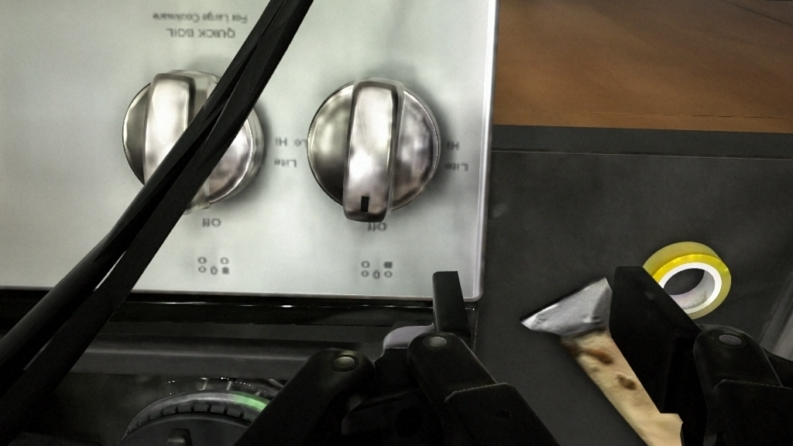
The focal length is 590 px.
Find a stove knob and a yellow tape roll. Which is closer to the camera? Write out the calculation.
Stove knob: at (373, 165), depth ≈ 20.1 cm
Yellow tape roll: at (690, 254), depth ≈ 31.8 cm
Depths: 20.1 < 31.8
Closer to the camera: stove knob
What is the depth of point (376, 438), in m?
0.11
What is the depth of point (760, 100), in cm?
48.3
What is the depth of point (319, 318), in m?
0.27
